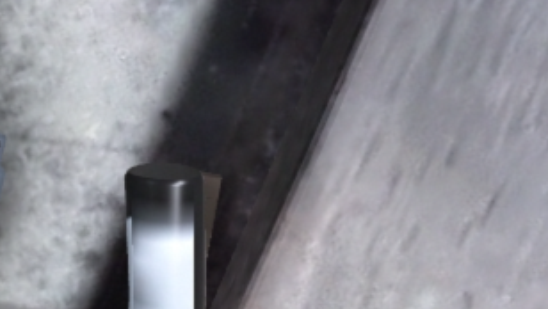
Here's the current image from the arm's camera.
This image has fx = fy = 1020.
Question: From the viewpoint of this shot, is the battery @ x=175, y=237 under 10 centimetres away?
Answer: No.

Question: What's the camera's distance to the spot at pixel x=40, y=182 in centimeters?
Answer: 31.3 centimetres.

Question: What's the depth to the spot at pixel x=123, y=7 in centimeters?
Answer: 30.4 centimetres.

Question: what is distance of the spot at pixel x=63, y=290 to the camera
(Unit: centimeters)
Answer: 32.2 centimetres.

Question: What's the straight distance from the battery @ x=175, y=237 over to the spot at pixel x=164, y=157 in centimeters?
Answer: 17.8 centimetres.

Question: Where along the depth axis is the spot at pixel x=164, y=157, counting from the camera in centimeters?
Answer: 31.6 centimetres.

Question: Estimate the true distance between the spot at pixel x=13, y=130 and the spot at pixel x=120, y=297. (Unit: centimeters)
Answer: 6.4 centimetres.

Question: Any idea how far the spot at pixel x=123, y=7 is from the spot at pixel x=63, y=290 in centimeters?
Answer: 9.2 centimetres.

